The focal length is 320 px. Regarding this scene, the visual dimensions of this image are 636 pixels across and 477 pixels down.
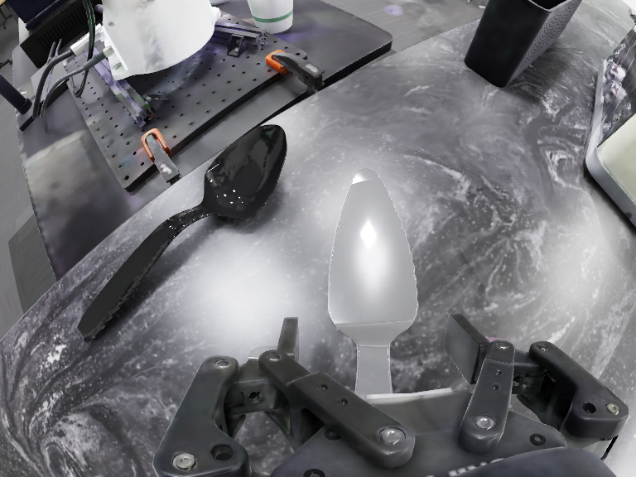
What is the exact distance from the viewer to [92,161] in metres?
0.37

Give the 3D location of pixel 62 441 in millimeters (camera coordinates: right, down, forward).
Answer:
(-212, 169, 167)

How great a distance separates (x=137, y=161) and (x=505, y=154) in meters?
0.41

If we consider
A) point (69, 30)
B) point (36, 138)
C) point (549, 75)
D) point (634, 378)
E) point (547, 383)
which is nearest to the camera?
point (547, 383)

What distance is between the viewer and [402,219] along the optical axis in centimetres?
22.9

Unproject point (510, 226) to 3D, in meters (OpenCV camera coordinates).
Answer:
(0.155, -0.010, 0.226)

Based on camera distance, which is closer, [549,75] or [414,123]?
[414,123]

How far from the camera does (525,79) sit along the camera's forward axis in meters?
0.29

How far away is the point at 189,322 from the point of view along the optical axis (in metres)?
0.20

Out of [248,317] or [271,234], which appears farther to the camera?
[271,234]

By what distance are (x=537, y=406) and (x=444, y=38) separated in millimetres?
381

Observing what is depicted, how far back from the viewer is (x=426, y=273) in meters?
0.21

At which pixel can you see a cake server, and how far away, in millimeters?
[382,314], 195 millimeters

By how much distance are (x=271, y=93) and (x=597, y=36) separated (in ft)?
2.10

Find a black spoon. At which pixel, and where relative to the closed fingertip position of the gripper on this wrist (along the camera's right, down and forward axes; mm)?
(250, 157), offset (-80, -108, 65)

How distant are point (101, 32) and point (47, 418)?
1.469 feet

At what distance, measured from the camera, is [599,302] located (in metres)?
0.20

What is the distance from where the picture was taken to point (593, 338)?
18.9 centimetres

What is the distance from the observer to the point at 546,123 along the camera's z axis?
0.873 feet
